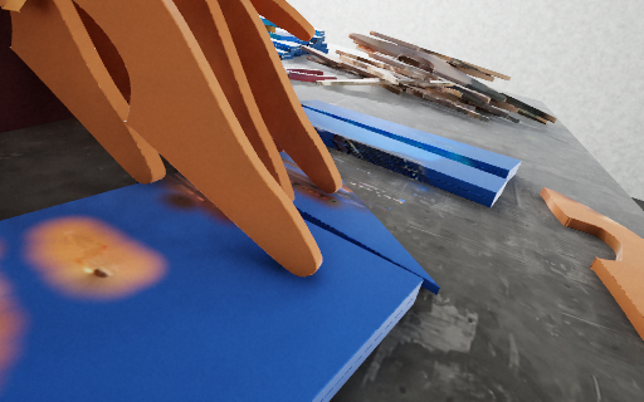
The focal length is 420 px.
1. camera to the surface at [503, 138] distance pls
In centimeters, please. Number only.
70.1
2. How far does the surface at [362, 205] sit from the long blue slab at [372, 151] (centimeters)? Number only.
12.3
3. In this picture, how far from the camera is the long blue slab at [372, 151] (centimeters)? Number only.
42.9
4. What's the distance from my viewpoint to the surface at [472, 190] (centimeters)? Number only.
39.7
5. How far back from the lens is the surface at [362, 205] (centimeters)? Number only.
32.1
6. 50 centimetres: is the surface at [642, 361] farther than that from the camera?
no
7. Note to self: check how much farther the surface at [449, 192] is from the camera than the surface at [79, 135]. In centimeters, please. Number only.
7.2
8. Is the separation between the surface at [364, 255] and the camera under 30 centimetres?
yes
